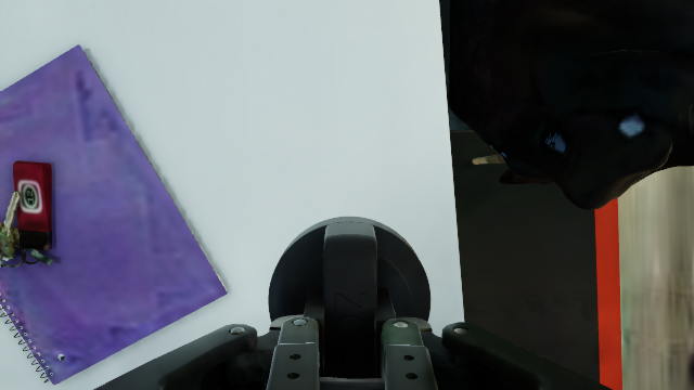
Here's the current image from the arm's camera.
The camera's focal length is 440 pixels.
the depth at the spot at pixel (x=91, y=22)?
The image puts the spot at pixel (x=91, y=22) at a depth of 40.7 cm.
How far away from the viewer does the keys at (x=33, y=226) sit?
From the viewpoint of this photo, the keys at (x=33, y=226) are 41.5 cm away.
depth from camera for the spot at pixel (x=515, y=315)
Measured from the camera, the spot at pixel (x=515, y=315) is 119.2 cm away.
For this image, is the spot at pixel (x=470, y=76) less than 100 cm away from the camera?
yes
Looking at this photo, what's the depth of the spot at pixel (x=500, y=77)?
From where the picture was taken, the spot at pixel (x=500, y=77) is about 49.6 cm away.
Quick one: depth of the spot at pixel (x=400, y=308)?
The spot at pixel (x=400, y=308) is at a depth of 19.5 cm.
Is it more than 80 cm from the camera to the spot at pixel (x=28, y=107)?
no
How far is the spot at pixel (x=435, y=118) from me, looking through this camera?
Seen from the camera, the spot at pixel (x=435, y=118) lies at a depth of 41.2 cm.
